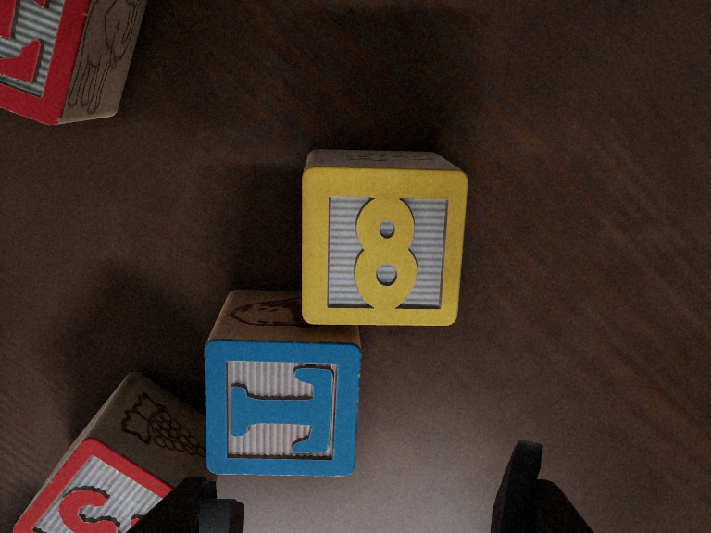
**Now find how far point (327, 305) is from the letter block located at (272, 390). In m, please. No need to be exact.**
Close to 0.02m.

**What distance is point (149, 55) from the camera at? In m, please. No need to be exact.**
0.13m.

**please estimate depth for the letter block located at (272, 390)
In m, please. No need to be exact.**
Close to 0.12m.

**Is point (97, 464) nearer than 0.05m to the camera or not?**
no

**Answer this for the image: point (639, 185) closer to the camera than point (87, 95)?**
no

